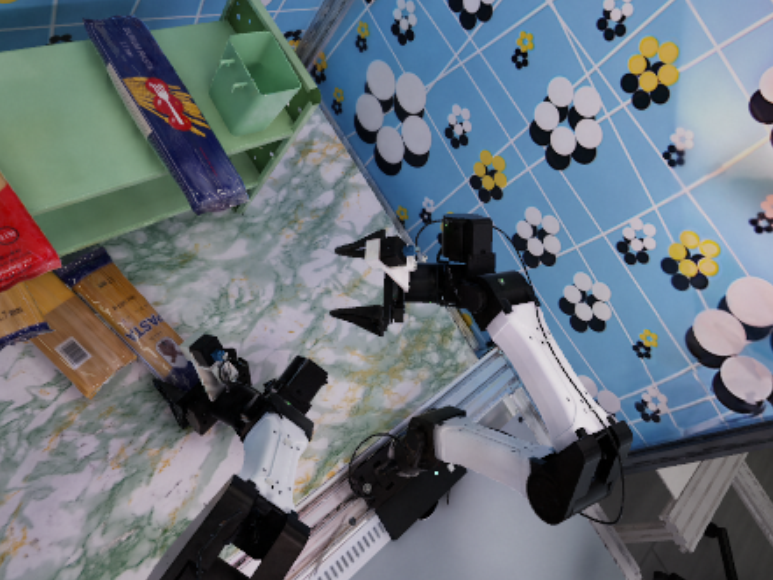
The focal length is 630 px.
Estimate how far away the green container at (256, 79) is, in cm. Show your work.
Actual size ≈ 11.3 cm
Edges: (227, 42), (272, 120)
Apparent size = √((272 − 227)² + (120 − 42)²) = 90 px
Distance from the camera = focal length × actual size / apparent size = 630 × 11.3 / 90 = 79.1 cm
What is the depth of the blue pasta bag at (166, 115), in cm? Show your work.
Actual size ≈ 27.2 cm
Edges: (107, 17), (225, 210)
Apparent size = √((225 − 107)² + (210 − 17)²) = 226 px
Distance from the camera = focal length × actual size / apparent size = 630 × 27.2 / 226 = 75.8 cm
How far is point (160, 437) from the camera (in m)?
0.884
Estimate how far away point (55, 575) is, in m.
0.760
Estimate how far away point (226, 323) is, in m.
1.004
